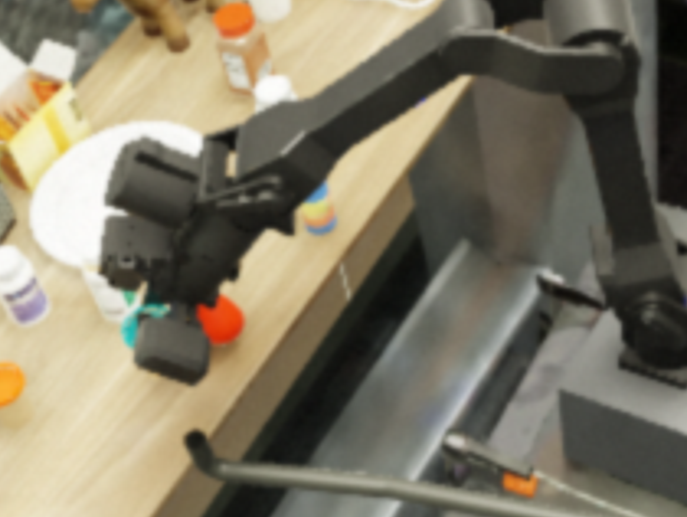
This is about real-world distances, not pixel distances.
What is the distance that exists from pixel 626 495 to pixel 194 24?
77.2 cm

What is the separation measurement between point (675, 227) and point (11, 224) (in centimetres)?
72.6

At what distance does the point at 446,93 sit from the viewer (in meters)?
1.503

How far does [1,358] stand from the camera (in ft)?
4.472

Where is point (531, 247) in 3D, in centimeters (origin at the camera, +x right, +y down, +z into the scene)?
(31.3, -1.8, 234.2)

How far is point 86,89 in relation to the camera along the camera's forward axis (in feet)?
5.330

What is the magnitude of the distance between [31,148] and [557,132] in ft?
3.039

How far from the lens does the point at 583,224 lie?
7.477 feet

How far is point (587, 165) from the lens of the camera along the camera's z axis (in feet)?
7.131

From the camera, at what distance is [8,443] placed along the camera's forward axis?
50.71 inches

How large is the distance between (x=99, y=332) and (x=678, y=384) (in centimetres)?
56.0

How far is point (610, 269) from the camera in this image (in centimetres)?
111.1

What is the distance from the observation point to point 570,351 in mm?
1435

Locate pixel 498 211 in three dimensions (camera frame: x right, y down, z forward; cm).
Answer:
(25.2, -7.7, 228.3)

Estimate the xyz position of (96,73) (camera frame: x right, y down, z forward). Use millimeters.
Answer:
(-303, -227, 1642)

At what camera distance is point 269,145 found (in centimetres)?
101.7

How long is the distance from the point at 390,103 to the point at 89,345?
512 millimetres

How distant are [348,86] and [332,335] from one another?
5.364ft
